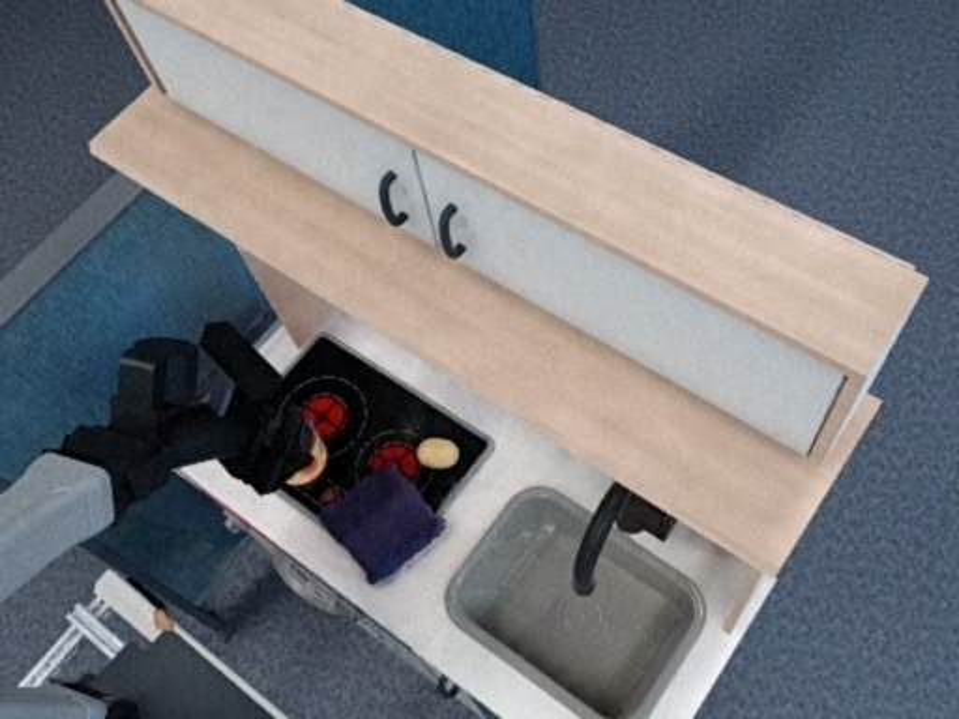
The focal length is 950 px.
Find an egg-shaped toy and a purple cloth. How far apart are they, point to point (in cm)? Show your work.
Egg-shaped toy: at (442, 455), depth ≈ 104.0 cm
Purple cloth: at (398, 512), depth ≈ 103.9 cm
Offset in the image plane ≈ 7.8 cm
Depth offset = 104.0 - 103.9 = 0.1 cm
Straight-line distance = √(offset in the image plane² + depth offset²) = √(7.8² + 0.1²) = 7.8 cm
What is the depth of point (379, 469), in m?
1.07
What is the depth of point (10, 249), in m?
2.11
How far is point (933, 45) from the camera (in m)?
2.09
